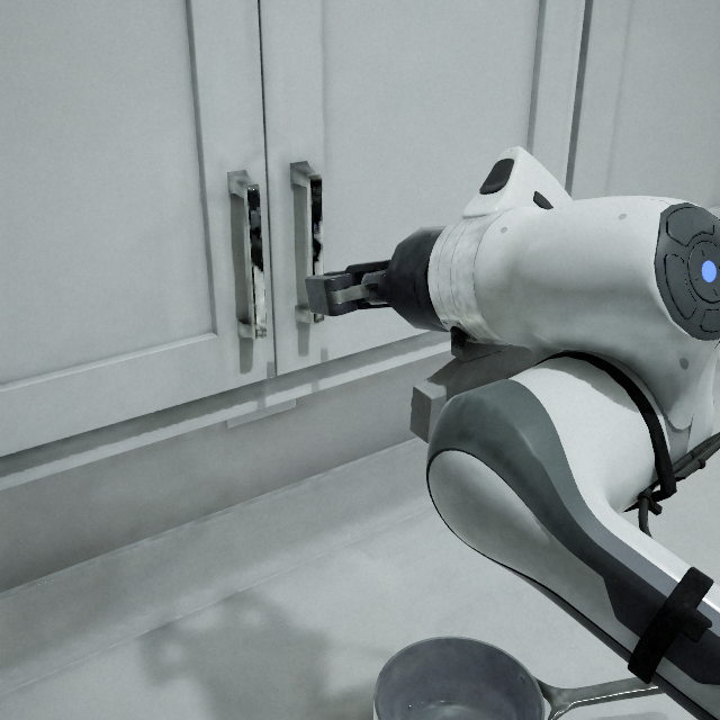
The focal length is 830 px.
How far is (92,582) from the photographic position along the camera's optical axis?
113.7 centimetres

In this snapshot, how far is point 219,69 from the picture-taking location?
25.86 inches

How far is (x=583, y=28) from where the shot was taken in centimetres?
88.0

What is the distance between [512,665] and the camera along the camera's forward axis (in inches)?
40.73

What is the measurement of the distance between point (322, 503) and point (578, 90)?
74.3 cm

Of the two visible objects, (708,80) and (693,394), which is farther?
(708,80)

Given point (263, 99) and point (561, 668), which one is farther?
point (561, 668)

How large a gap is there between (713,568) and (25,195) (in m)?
1.199

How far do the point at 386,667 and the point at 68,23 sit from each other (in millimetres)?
788

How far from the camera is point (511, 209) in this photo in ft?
1.682

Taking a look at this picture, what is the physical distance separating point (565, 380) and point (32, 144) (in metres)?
0.420

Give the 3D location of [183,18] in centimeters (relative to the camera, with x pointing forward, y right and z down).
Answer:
(63.6, -13.5, -26.2)

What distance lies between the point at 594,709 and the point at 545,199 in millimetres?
810

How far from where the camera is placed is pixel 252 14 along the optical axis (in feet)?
2.153

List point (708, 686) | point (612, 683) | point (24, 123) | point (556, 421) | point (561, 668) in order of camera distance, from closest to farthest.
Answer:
point (708, 686) < point (556, 421) < point (24, 123) < point (612, 683) < point (561, 668)

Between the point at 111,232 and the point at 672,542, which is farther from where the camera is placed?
the point at 672,542

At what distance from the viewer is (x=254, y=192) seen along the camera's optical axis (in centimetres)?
68.0

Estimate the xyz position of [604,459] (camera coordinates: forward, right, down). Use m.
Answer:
(0.426, 0.126, 0.051)

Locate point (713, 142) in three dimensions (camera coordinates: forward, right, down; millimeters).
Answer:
(1088, 464, -285)

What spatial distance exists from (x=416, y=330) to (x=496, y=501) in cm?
48.0

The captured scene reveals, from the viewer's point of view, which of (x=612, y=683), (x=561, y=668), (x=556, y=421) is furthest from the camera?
(x=561, y=668)

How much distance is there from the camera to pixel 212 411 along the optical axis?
794mm

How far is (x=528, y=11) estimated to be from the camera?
2.720 ft
